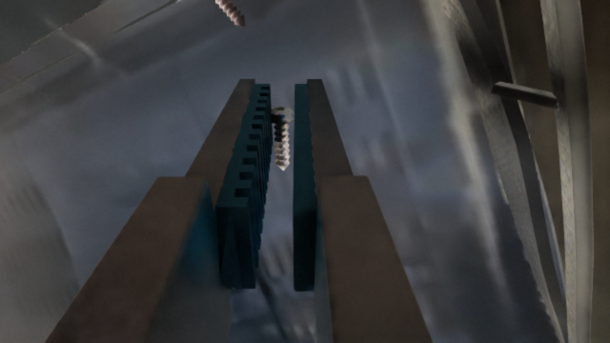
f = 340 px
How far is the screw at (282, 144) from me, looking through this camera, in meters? Approximately 0.089 m.
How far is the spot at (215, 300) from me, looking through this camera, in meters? Approximately 0.043 m.
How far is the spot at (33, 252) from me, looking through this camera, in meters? Approximately 0.171 m.
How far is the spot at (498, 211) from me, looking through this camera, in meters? Approximately 0.096 m.
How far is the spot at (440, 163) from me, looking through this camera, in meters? Approximately 0.100 m.
